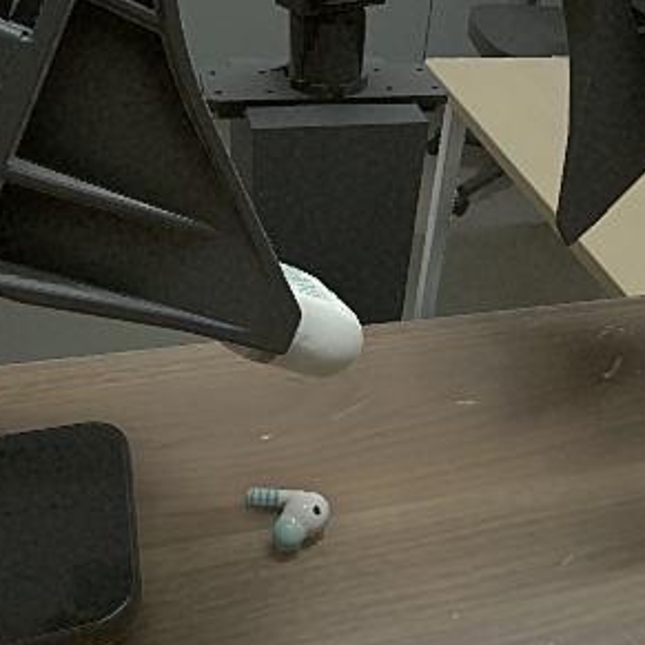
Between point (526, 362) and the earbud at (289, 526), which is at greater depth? Out of point (526, 362) and the earbud at (289, 526), the one further from the camera is point (526, 362).
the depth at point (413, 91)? The image puts point (413, 91) at a depth of 612 millimeters.
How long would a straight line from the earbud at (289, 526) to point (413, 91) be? Between the earbud at (289, 526) and point (413, 91), the distance is 429 millimeters.
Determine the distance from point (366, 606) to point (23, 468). In the real scene, point (366, 606) and point (23, 468) are separated by 133 millimeters, point to point.
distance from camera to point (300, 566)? Seen from the camera, point (300, 566) lies at a depth of 287 millimeters.
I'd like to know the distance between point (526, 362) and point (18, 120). Between point (526, 362) and point (18, 120), the distance is 285 millimeters.
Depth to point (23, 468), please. The distance from the camera to point (23, 468) comes out to 294 millimeters.
